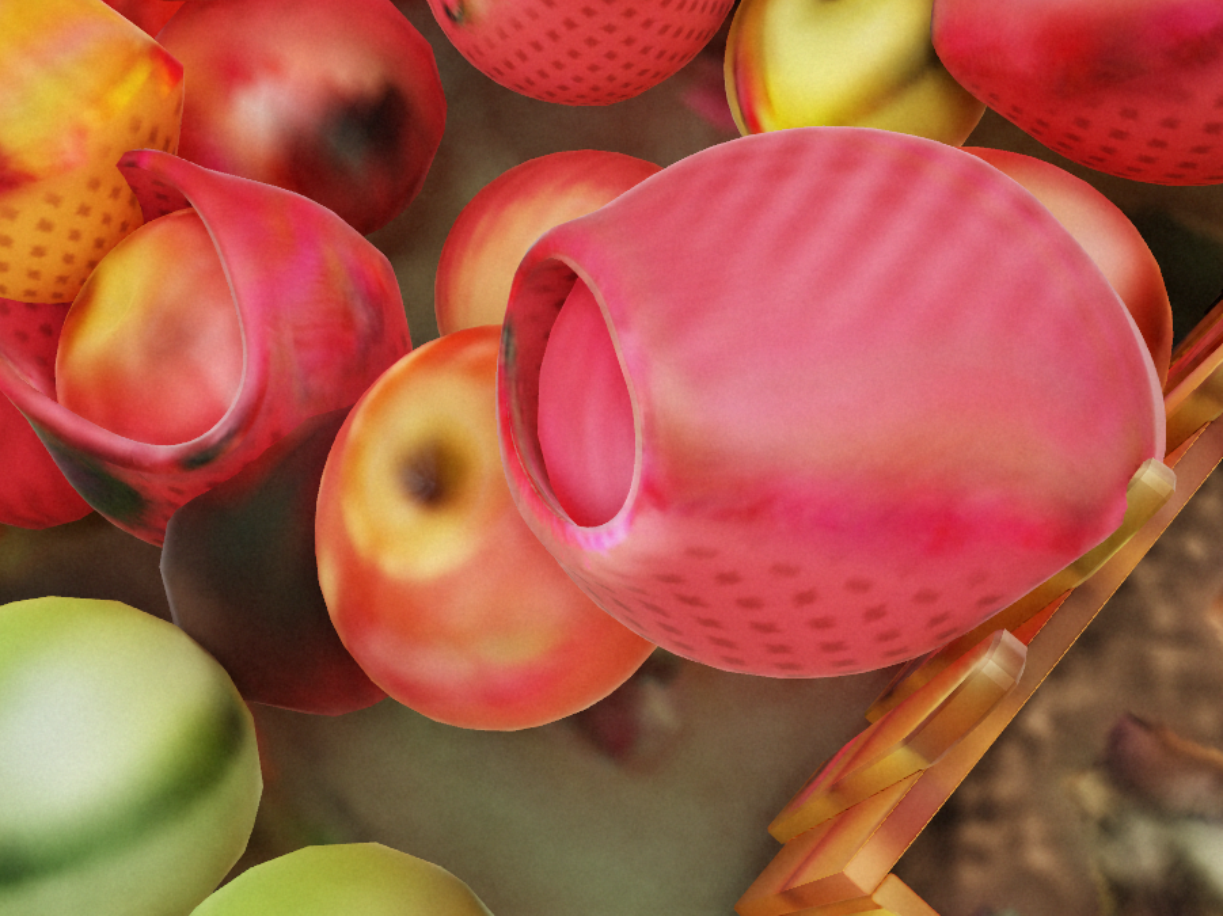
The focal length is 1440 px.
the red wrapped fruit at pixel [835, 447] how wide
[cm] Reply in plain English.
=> Roughly 8.7 centimetres.
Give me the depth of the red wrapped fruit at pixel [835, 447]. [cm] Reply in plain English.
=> 18.3 centimetres from the camera.
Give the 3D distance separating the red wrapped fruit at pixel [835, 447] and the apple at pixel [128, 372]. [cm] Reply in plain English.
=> approx 15.8 centimetres
